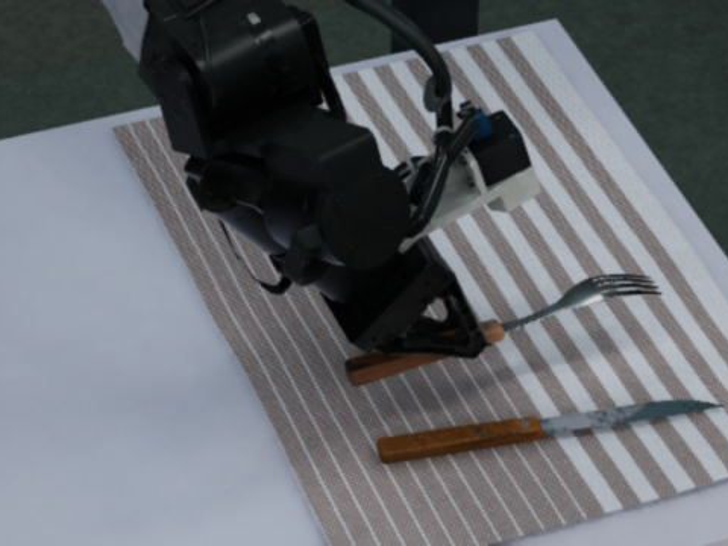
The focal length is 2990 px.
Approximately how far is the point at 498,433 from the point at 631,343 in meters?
0.124

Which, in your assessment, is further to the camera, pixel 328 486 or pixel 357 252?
pixel 328 486

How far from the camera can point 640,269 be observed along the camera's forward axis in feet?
6.130

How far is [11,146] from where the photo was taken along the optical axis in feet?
6.449

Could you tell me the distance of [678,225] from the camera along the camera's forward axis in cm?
190.6

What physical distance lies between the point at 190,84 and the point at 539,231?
14.98 inches

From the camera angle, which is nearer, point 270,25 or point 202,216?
point 270,25

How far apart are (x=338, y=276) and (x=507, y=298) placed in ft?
0.709

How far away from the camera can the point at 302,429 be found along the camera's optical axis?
1756mm

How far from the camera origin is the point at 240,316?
1.834m

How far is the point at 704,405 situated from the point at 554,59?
36.1 cm

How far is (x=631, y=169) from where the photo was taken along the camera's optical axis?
1.946 m

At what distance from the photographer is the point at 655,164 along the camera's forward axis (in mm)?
1954

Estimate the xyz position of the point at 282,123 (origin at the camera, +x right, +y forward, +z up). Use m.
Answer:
(-0.043, 1.600, 0.080)

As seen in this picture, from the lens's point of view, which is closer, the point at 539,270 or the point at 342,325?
the point at 342,325

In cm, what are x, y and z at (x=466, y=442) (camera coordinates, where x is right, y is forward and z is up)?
(5.9, 173.7, -9.8)

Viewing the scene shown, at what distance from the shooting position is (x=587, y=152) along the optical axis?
1959mm
